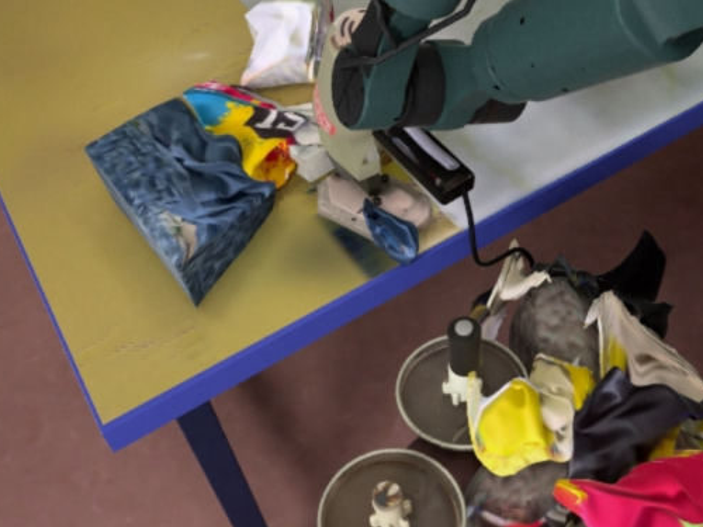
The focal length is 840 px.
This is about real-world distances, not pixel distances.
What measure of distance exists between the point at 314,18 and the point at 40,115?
372mm

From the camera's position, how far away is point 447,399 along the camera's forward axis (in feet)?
2.352

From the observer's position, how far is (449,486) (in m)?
0.660

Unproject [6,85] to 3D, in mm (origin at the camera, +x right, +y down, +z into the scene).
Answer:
(-464, -240, 1122)

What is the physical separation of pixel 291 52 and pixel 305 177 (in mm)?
186

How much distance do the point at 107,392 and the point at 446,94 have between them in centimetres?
41.3

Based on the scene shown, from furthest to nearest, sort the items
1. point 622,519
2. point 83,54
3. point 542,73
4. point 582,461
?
point 83,54
point 582,461
point 622,519
point 542,73

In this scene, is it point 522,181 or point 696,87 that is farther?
point 696,87

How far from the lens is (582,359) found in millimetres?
717

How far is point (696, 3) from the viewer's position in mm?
376

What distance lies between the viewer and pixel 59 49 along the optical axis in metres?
1.165

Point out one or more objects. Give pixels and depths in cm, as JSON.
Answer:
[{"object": "blue cloth", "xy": [388, 235], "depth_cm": 78.6}]

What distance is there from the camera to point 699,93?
93.3cm

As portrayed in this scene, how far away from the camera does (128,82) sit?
109.1 centimetres

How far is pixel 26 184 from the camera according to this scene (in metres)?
0.976

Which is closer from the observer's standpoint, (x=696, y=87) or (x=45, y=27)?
(x=696, y=87)

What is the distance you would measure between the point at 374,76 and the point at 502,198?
1.142ft

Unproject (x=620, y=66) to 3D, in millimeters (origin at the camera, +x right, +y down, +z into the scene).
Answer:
(138, -101, 423)
